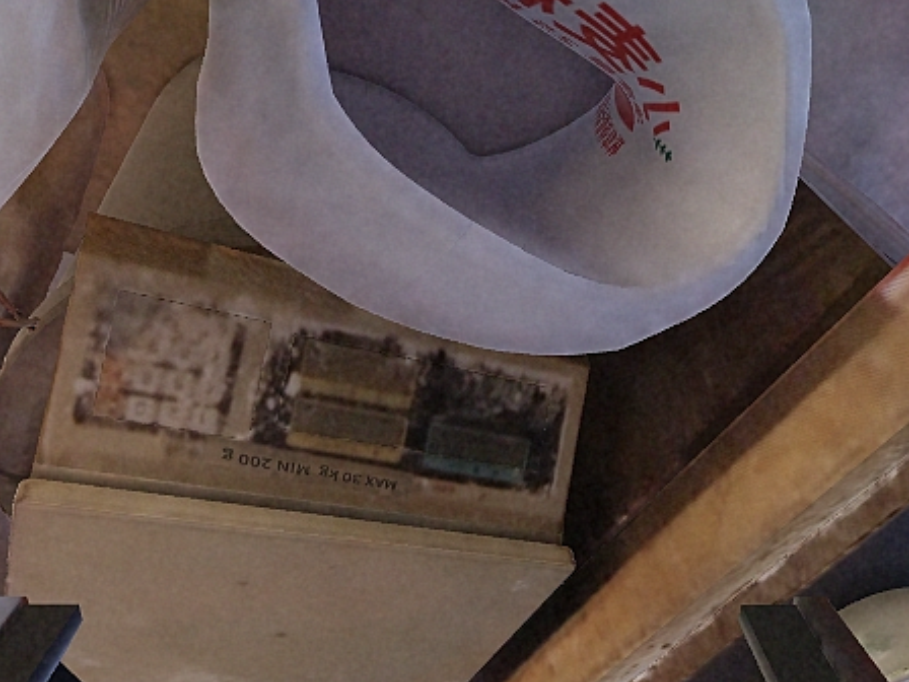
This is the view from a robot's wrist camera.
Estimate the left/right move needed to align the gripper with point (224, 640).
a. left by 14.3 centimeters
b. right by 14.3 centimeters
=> a
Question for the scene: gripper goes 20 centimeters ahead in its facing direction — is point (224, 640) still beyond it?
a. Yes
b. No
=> a
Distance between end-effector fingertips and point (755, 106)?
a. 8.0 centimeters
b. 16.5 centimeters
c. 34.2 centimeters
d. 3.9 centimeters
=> c
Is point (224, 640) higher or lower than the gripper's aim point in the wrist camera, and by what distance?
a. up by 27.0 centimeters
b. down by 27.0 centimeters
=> b
